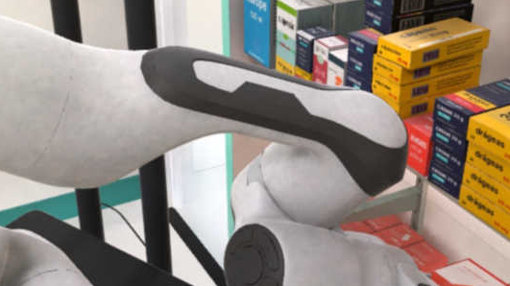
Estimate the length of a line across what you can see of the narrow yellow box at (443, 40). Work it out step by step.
Actual size ≈ 13.6 cm
Opposite edges: (380, 57), (488, 29)
Size in the image = √((488 - 380)² + (57 - 29)²) = 112 px
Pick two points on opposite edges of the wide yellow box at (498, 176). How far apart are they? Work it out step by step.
Actual size ≈ 12.8 cm
Opposite edges: (491, 226), (509, 105)
Size in the image = √((509 - 491)² + (226 - 105)²) = 122 px
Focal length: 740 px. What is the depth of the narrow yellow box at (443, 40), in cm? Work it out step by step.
Depth = focal length × actual size / size in the image = 740 × 13.6 / 112 = 89.9 cm
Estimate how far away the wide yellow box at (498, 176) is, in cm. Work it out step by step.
Depth = focal length × actual size / size in the image = 740 × 12.8 / 122 = 77.6 cm
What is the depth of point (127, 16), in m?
1.218
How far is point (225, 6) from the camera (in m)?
1.190
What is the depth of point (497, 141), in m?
0.734
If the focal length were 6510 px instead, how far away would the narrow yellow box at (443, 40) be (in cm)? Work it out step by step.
Depth = focal length × actual size / size in the image = 6510 × 13.6 / 112 = 790.5 cm
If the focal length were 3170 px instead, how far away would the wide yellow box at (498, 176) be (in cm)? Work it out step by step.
Depth = focal length × actual size / size in the image = 3170 × 12.8 / 122 = 332.6 cm
